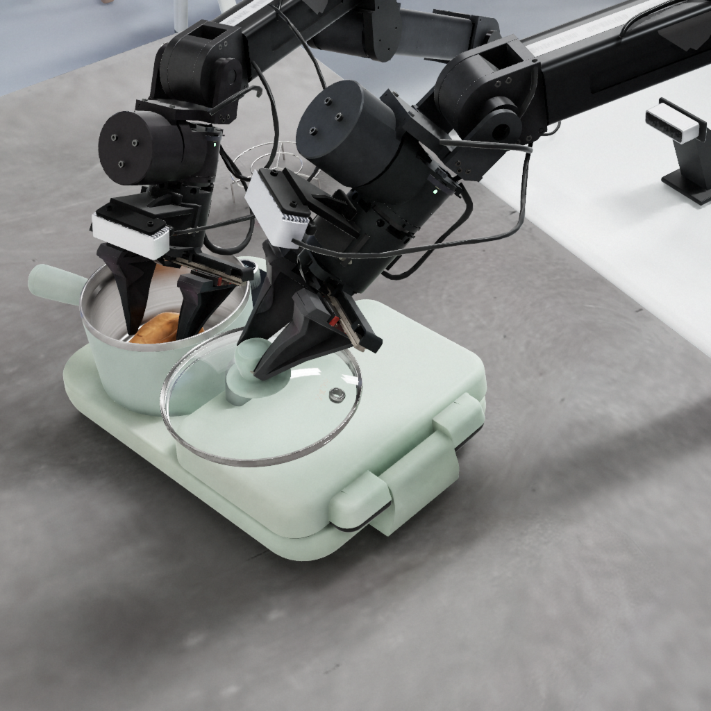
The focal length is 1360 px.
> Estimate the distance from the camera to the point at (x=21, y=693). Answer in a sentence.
Seen from the camera, the point at (x=21, y=693) lies at a depth of 109.4 cm.
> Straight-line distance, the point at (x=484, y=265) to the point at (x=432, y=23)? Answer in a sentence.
Measured point to point, the point at (x=484, y=265) and the point at (x=432, y=23) are 27.2 cm apart.
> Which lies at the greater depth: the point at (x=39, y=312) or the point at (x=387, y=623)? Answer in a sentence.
Of the point at (x=39, y=312) and the point at (x=387, y=623), the one farther from the camera is the point at (x=39, y=312).
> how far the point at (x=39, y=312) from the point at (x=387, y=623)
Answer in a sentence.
The distance from the point at (x=39, y=312) to the point at (x=387, y=623) is 57.8 cm.
